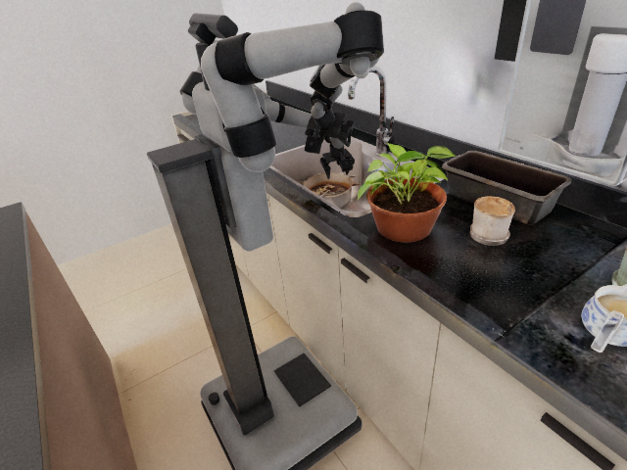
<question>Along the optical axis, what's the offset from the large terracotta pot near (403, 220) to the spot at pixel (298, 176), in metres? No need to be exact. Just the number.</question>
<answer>0.76</answer>
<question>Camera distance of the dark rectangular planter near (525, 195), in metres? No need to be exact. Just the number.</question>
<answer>1.05</answer>
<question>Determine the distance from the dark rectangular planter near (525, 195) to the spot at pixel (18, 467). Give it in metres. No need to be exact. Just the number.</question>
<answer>1.23</answer>
